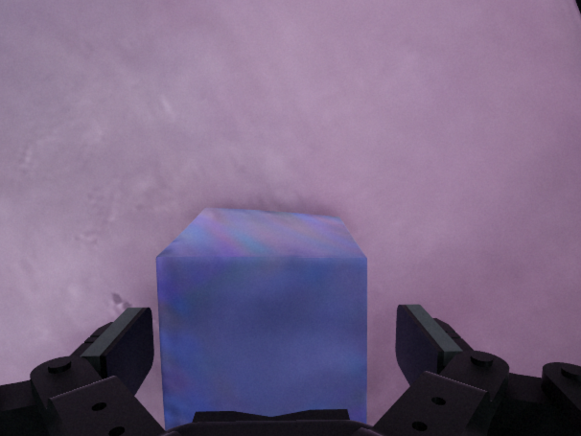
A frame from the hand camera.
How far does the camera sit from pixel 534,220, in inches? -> Around 8.2 inches
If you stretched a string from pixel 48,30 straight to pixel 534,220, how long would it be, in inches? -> Around 9.9 inches
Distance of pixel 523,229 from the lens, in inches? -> Around 8.2 inches
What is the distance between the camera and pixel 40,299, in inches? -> Around 8.1 inches
